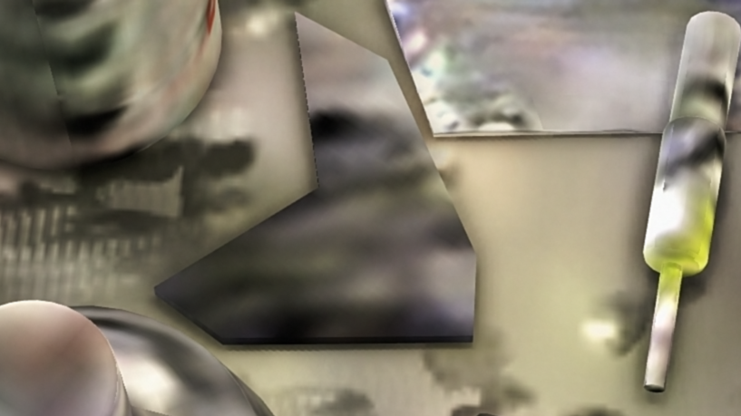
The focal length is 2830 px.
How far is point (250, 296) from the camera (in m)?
0.782
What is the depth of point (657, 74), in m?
0.818
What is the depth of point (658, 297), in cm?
78.0
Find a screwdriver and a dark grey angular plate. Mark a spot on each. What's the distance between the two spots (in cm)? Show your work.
Screwdriver: at (705, 64), depth ≈ 80.3 cm
Dark grey angular plate: at (412, 258), depth ≈ 78.8 cm
Difference in the image plane ≈ 10.0 cm
Depth difference = 80.3 - 78.8 = 1.5 cm
Distance = √(difference in the image plane² + depth difference²) = √(10.0² + 1.5²) = 10.1 cm
